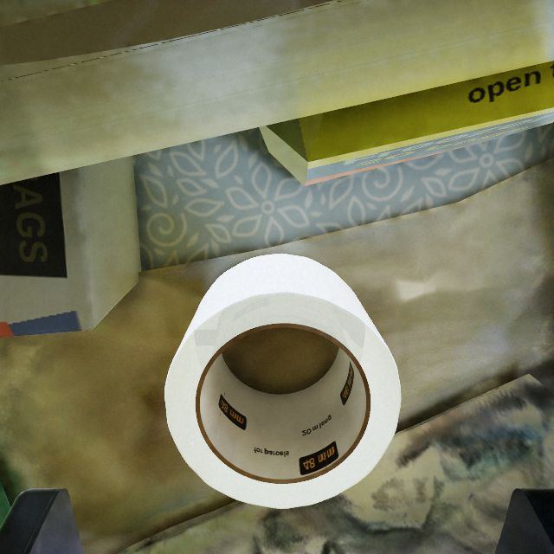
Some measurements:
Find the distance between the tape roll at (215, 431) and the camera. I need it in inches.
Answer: 5.2 in
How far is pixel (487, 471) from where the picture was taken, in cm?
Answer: 15.5 cm
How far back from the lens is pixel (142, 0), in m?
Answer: 0.065 m
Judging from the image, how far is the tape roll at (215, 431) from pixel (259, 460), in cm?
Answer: 1.5 cm
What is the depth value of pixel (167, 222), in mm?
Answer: 168 mm
